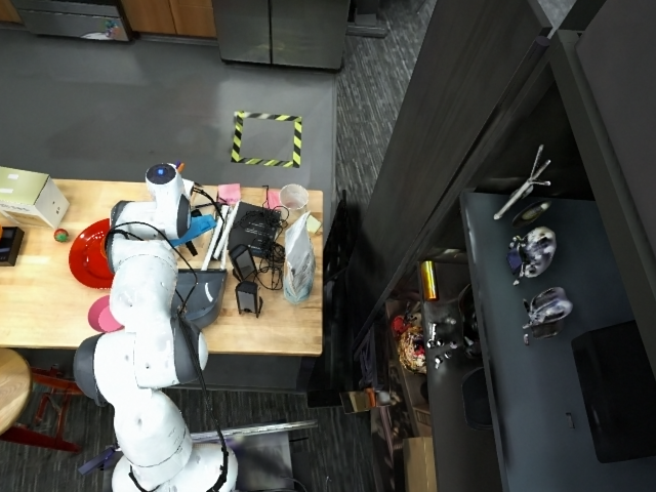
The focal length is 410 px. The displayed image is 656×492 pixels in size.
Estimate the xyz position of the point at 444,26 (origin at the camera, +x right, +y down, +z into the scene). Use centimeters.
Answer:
(26.4, -50.2, 94.8)

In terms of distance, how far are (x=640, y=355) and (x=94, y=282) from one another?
1363mm

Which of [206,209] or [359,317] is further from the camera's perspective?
[359,317]

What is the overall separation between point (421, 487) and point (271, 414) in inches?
43.25

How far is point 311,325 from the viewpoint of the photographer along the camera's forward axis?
1277mm

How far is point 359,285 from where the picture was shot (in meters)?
2.023

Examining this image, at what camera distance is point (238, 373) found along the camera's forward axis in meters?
2.152

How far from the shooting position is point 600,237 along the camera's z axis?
0.915 m

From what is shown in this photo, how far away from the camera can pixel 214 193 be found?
1.438 metres

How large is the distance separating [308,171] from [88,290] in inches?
69.94

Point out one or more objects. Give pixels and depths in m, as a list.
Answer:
- cardboard box (4, 191): 1.214 m
- black speaker (243, 291): 1.131 m

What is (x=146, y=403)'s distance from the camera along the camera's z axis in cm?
65.7

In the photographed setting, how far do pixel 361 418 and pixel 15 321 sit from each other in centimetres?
152.8

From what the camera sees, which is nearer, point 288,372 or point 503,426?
point 503,426

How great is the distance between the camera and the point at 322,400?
2.099 meters

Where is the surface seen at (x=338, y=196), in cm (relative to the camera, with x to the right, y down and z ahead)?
(6.7, -33.0, 272.8)

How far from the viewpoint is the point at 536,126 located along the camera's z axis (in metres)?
0.790
